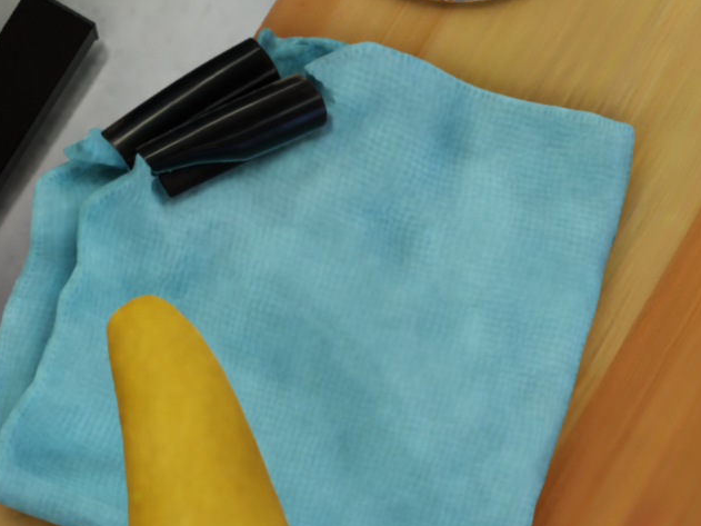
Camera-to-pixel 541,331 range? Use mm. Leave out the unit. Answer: 267
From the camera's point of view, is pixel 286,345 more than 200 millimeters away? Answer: Yep
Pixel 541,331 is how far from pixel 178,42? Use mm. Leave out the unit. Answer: 683
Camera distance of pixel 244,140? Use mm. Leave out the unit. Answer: 246
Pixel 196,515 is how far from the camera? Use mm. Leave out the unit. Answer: 152
